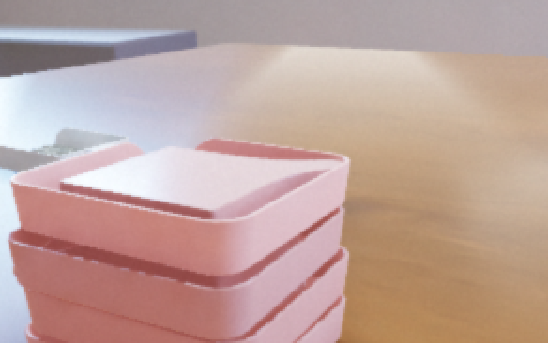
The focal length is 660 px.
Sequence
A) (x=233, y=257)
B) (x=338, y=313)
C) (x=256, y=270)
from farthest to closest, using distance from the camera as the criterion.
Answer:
(x=338, y=313), (x=256, y=270), (x=233, y=257)

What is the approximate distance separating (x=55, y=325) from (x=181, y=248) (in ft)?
0.139

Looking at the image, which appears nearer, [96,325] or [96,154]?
[96,325]

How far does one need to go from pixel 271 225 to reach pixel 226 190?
16 millimetres

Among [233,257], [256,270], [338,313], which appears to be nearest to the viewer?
[233,257]

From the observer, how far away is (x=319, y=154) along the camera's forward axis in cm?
17.3

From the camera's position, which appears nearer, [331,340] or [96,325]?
[96,325]

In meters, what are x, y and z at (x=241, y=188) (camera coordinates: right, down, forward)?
(-0.007, 0.004, 0.144)

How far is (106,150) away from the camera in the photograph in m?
0.173

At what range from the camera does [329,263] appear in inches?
6.94

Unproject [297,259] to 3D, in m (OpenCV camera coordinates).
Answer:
(0.005, 0.019, 0.142)

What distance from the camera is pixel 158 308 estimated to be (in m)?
0.127

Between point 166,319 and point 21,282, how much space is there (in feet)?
0.128

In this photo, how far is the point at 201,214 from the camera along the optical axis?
130mm

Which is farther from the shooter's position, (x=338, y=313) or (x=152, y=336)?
(x=338, y=313)

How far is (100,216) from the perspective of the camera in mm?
132

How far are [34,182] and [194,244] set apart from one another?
0.171ft

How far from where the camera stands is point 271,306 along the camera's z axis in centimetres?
13.4

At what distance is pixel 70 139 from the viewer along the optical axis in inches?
14.94

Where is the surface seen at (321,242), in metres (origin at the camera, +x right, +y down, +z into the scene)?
(0.011, 0.017, 0.154)

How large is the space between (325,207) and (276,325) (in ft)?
0.110

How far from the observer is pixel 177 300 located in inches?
4.86

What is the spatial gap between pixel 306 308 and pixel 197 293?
3.6 cm
